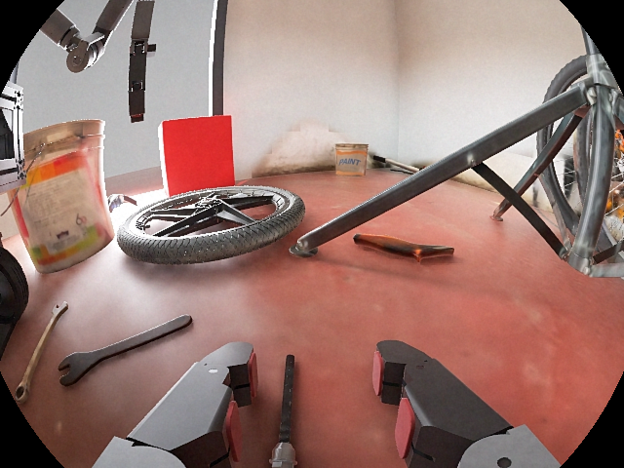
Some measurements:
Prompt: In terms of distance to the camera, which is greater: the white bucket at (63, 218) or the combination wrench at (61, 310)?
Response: the white bucket

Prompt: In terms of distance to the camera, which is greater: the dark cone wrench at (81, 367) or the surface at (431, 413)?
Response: the dark cone wrench at (81, 367)

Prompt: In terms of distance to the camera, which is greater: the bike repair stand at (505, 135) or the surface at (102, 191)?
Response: the surface at (102, 191)

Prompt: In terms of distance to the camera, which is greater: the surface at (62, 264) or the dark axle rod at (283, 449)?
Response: the surface at (62, 264)

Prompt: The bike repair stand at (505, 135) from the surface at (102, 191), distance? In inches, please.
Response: roughly 32.8 inches

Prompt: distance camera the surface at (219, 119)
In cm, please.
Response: roughly 85.8 centimetres

